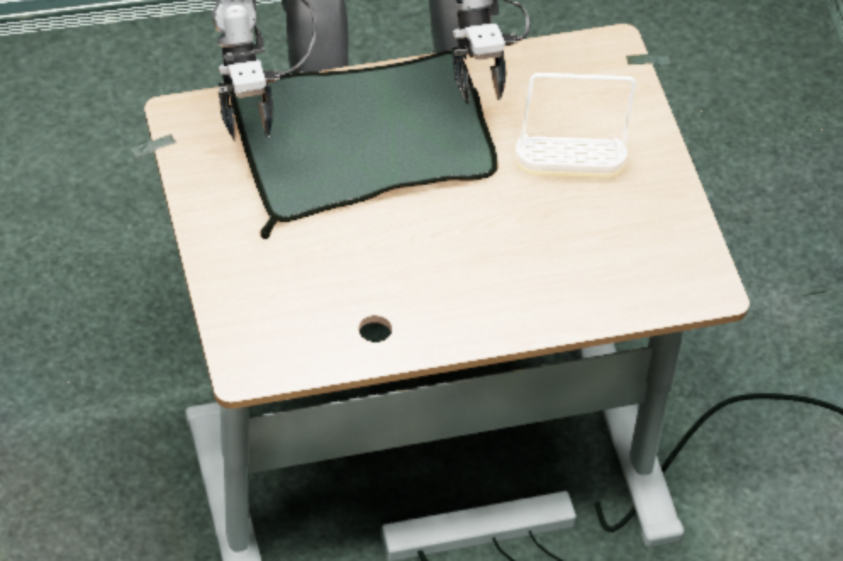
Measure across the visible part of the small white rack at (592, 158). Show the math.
Real size ≈ 15.9 cm
Opposite edges: (522, 122), (628, 128)
Size in pixels = √((628 - 522)² + (128 - 122)²) = 106 px
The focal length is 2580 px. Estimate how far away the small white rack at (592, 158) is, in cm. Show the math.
Distance from the camera = focal length · real size / size in pixels = 2580 · 15.9 / 106 = 387.0 cm
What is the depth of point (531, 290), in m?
3.777
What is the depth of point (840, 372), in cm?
447.9
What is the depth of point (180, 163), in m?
3.920
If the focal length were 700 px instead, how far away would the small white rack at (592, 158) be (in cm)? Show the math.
Distance from the camera = focal length · real size / size in pixels = 700 · 15.9 / 106 = 105.0 cm
